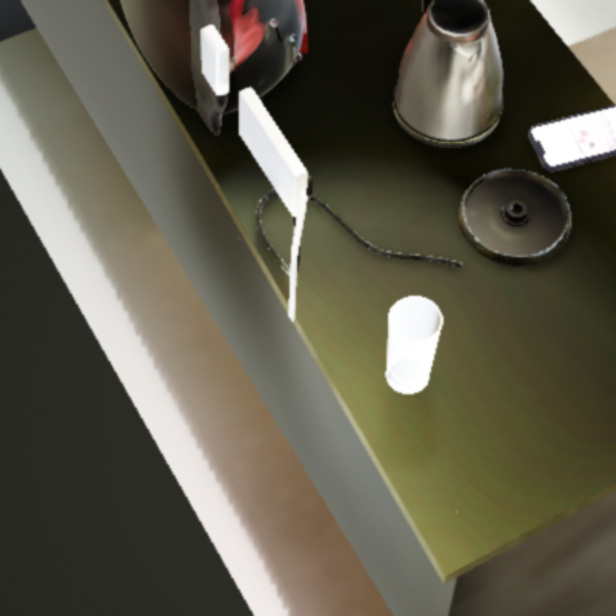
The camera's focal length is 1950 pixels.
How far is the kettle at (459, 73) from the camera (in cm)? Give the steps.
True size ≈ 14.0 cm
Endpoints: (399, 73), (501, 73)
Size in pixels = 501 - 399 = 102 px
Depth = focal length * true size / size in pixels = 1950 * 14.0 / 102 = 267.6 cm
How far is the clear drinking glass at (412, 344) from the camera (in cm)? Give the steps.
True size ≈ 6.1 cm
Endpoints: (388, 344), (437, 346)
Size in pixels = sqrt((437 - 388)^2 + (346 - 344)^2) = 49 px
Depth = focal length * true size / size in pixels = 1950 * 6.1 / 49 = 242.8 cm
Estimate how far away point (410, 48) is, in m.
2.65
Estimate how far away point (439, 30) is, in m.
2.58
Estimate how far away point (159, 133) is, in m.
2.98
